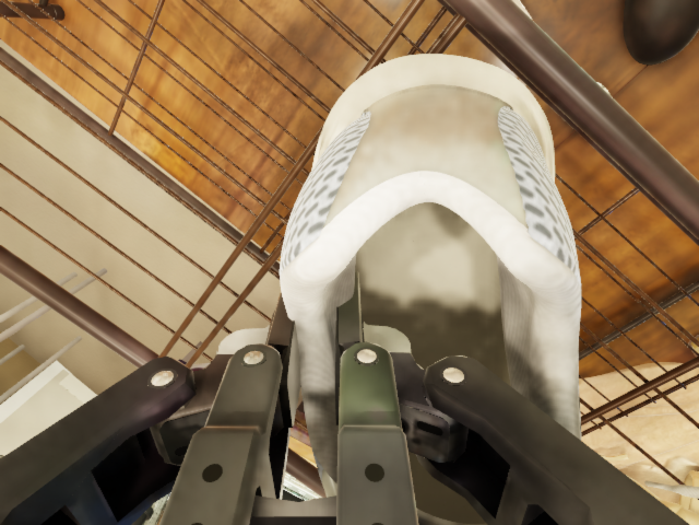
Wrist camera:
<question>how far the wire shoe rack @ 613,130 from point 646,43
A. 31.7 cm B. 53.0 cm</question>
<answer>A. 31.7 cm</answer>
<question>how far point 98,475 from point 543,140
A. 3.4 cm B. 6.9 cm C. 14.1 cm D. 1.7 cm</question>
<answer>C. 14.1 cm</answer>
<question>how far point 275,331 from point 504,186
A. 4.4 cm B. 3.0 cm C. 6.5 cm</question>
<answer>C. 6.5 cm</answer>
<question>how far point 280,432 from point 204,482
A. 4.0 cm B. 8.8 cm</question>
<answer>A. 4.0 cm</answer>
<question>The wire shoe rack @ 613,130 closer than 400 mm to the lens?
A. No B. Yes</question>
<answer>B. Yes</answer>
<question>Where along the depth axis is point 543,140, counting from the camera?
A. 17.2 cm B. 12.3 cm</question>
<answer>B. 12.3 cm</answer>
